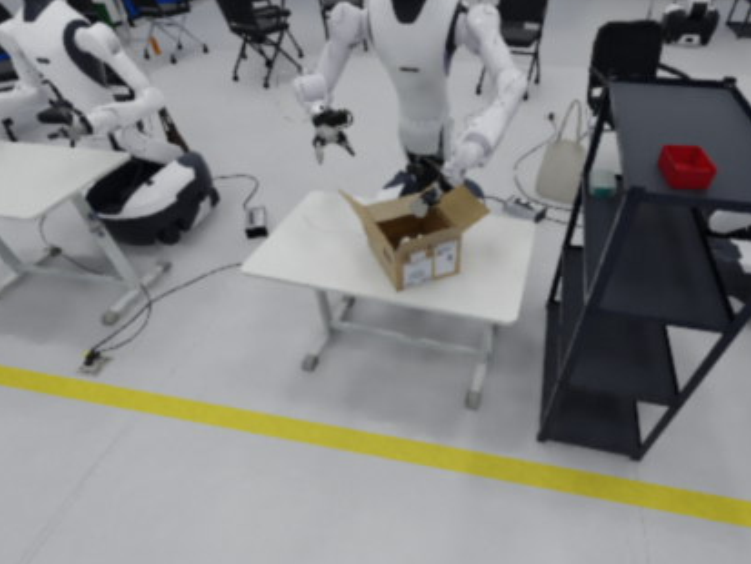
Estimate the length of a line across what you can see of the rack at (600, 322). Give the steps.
Physical span ≈ 128.4 cm
Edge pixels: (636, 460), (736, 85)
Span in pixels = √((736 - 636)² + (460 - 85)²) = 388 px
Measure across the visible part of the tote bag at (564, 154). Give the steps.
Physical span ≈ 61.3 cm
Edge pixels: (553, 199), (579, 100)
Span in pixels = √((579 - 553)² + (199 - 100)²) = 102 px
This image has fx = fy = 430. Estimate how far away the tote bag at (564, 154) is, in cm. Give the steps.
Distance from the camera = focal length × physical span / span in pixels = 430 × 61.3 / 102 = 258.4 cm
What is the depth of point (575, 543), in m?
1.44
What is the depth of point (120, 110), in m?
2.00
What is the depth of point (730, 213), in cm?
195.3
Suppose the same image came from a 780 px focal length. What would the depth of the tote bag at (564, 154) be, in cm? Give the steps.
Distance from the camera = focal length × physical span / span in pixels = 780 × 61.3 / 102 = 468.8 cm
